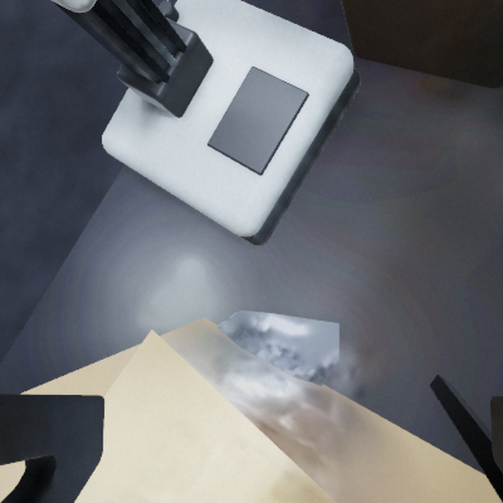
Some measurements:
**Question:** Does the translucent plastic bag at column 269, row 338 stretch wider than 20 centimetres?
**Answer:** No.

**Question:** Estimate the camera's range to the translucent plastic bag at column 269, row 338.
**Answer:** The translucent plastic bag at column 269, row 338 sits about 77 centimetres away.

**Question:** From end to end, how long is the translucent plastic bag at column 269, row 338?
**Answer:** 27 centimetres, roughly.

